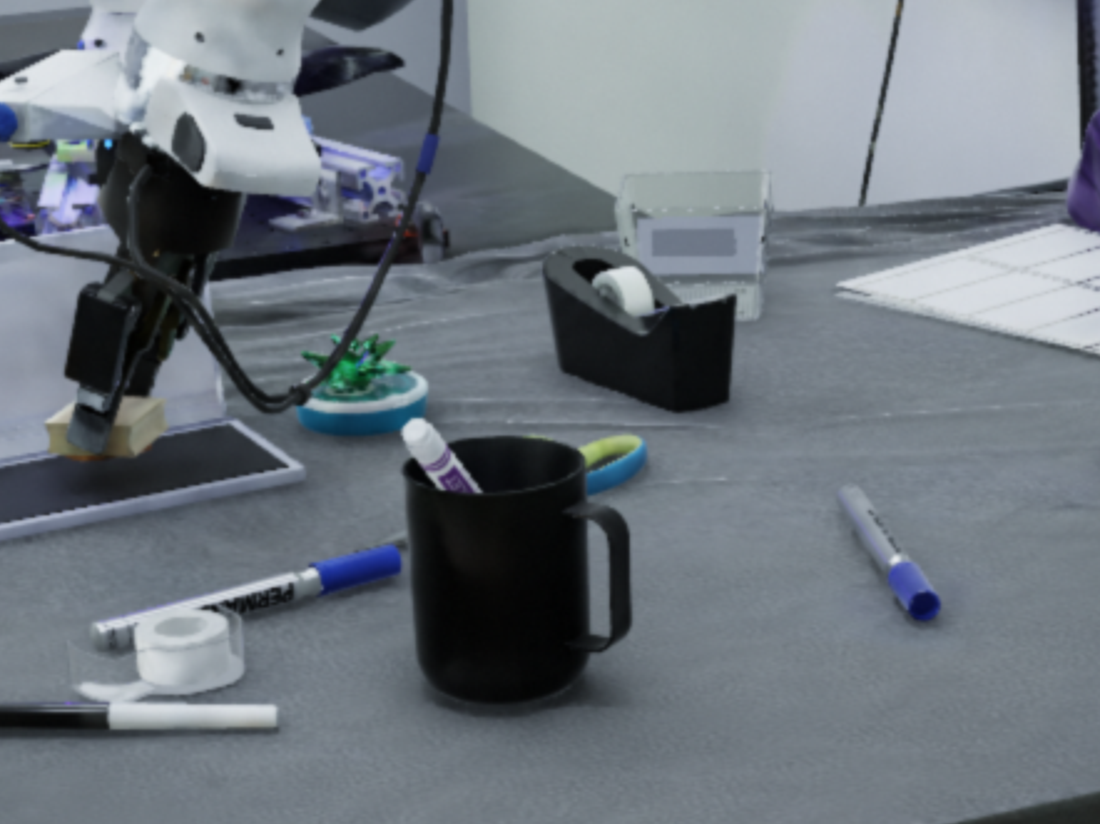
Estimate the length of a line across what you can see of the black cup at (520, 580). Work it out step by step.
True size ≈ 12.5 cm
Edge pixels: (510, 435), (530, 701)
Apparent size = sqrt((530 - 510)^2 + (701 - 435)^2) = 267 px
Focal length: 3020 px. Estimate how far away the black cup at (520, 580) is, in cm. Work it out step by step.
Distance = focal length * true size / apparent size = 3020 * 12.5 / 267 = 141.4 cm
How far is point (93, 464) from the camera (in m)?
1.672
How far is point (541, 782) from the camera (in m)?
1.269
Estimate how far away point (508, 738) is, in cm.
131.4
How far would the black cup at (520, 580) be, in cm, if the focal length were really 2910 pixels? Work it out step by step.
Distance = focal length * true size / apparent size = 2910 * 12.5 / 267 = 136.2 cm
